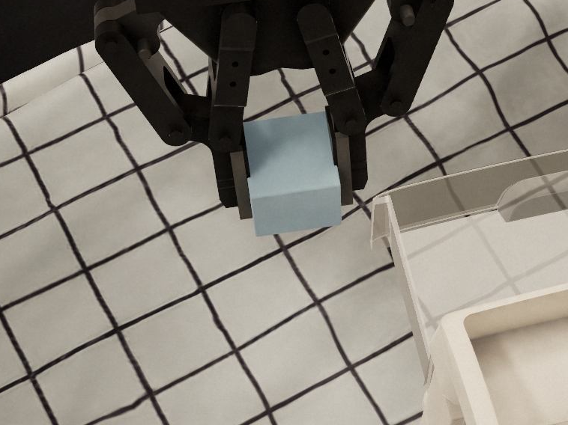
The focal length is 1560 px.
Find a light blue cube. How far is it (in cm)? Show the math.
Location: (294, 203)
Endpoints: (284, 116), (300, 230)
Size in the image = sqrt((300 - 284)^2 + (230 - 116)^2) = 115 px
Physical size: about 4.8 cm
Distance = focal length * physical size / size in the image = 1560 * 4.8 / 115 = 65.1 cm
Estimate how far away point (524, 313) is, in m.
0.590
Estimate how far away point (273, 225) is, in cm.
63.3
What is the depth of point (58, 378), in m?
0.779
